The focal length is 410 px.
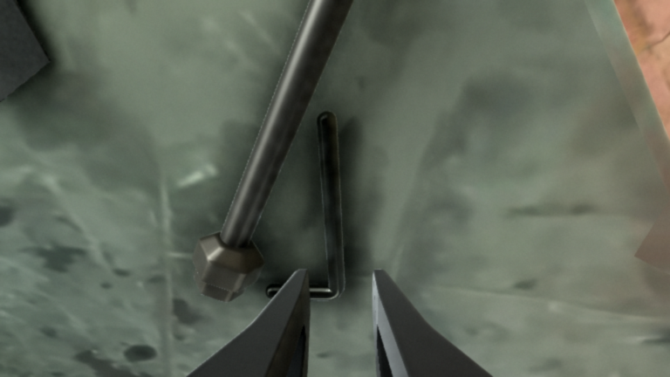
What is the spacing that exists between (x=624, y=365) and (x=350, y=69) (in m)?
0.159

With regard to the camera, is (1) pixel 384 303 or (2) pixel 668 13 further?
(2) pixel 668 13

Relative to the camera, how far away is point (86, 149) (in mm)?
119

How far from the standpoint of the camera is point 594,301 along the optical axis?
5.69 inches

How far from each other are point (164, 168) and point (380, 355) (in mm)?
81

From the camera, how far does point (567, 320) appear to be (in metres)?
0.149

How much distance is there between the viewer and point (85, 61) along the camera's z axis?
107mm

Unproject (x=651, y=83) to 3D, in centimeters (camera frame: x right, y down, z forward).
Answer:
(62.8, -20.9, 80.7)

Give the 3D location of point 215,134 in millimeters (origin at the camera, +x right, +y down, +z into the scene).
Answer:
(-34, -15, 117)

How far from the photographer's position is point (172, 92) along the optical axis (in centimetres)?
11.1

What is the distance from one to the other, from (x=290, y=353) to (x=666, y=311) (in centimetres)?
14.4

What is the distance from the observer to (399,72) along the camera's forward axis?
0.107 meters

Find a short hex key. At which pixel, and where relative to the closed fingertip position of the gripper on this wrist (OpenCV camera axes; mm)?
(330, 187), offset (-3, -28, 2)

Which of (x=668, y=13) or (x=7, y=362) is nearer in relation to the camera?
(x=7, y=362)

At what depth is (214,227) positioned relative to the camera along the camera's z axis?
132 millimetres

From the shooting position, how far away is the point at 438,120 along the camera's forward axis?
4.46 inches

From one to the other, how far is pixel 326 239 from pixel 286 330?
0.052 m

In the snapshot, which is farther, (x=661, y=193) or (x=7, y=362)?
(x=7, y=362)
